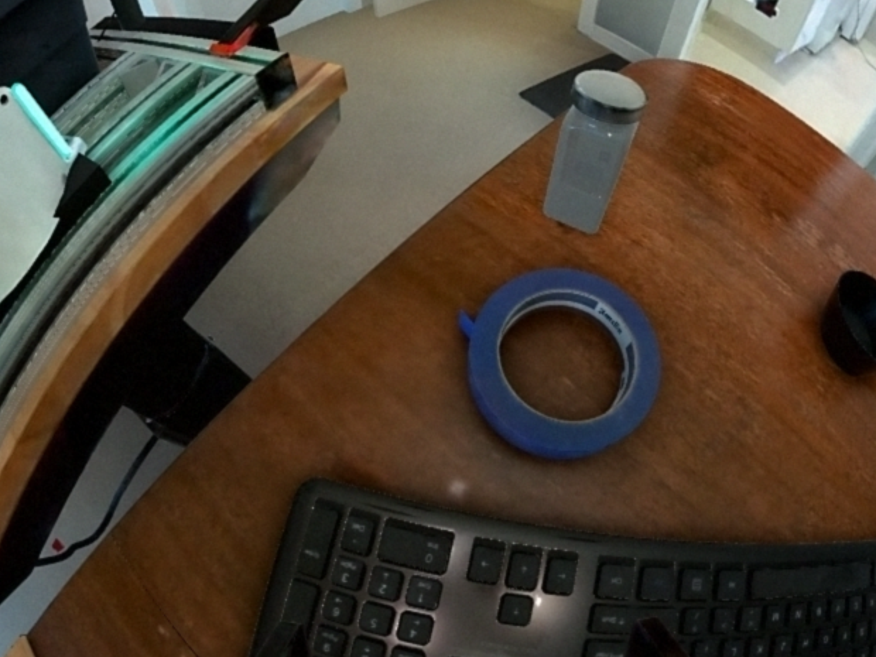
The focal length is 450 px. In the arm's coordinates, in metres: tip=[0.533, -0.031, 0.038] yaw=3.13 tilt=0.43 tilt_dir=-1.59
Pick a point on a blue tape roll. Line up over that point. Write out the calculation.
Blue tape roll: at (572, 298)
Spot straight below the gripper: (462, 590)
Error right in the image ≈ 0.067 m
Error up in the image ≈ 0.160 m
Image right, in the arm's axes = (cos(yaw), sin(yaw)) = (cos(3.13), sin(3.13)) = (-1.000, 0.012)
Image up, in the arm's axes = (-sin(yaw), cos(yaw)) = (-0.012, -1.000)
Move = error right × image right + error up × image up = 0.067 × (-1.000, 0.012) + 0.160 × (-0.012, -1.000) = (-0.069, -0.159) m
Goal = tip + move = (0.533, -0.031) + (-0.069, -0.159) = (0.464, -0.190) m
Distance to move = √((-0.069)² + (-0.159)²) = 0.173 m
Already lined up (within 0.02 m)? 0.173 ≥ 0.02, so no
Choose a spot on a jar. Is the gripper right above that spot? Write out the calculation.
Jar: at (601, 147)
Spot straight below the gripper: (462, 590)
Error right in the image ≈ 0.080 m
Error up in the image ≈ 0.225 m
Image right, in the arm's axes = (cos(yaw), sin(yaw)) = (cos(3.13), sin(3.13)) = (-1.000, 0.012)
Image up, in the arm's axes = (-sin(yaw), cos(yaw)) = (-0.012, -1.000)
Move = error right × image right + error up × image up = 0.080 × (-1.000, 0.012) + 0.225 × (-0.012, -1.000) = (-0.083, -0.224) m
Goal = tip + move = (0.533, -0.031) + (-0.083, -0.224) = (0.450, -0.255) m
Distance to move = √((-0.083)² + (-0.224)²) = 0.239 m
Lined up (within 0.02 m)? 0.239 ≥ 0.02, so no
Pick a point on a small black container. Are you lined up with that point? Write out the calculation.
Small black container: at (871, 341)
Spot straight below the gripper: (462, 590)
Error right in the image ≈ 0.348 m
Error up in the image ≈ 0.132 m
Image right, in the arm's axes = (cos(yaw), sin(yaw)) = (cos(3.13), sin(3.13)) = (-1.000, 0.012)
Image up, in the arm's axes = (-sin(yaw), cos(yaw)) = (-0.012, -1.000)
Move = error right × image right + error up × image up = 0.348 × (-1.000, 0.012) + 0.132 × (-0.012, -1.000) = (-0.350, -0.128) m
Goal = tip + move = (0.533, -0.031) + (-0.350, -0.128) = (0.183, -0.159) m
Distance to move = √((-0.350)² + (-0.128)²) = 0.373 m
Lined up (within 0.02 m)? 0.373 ≥ 0.02, so no
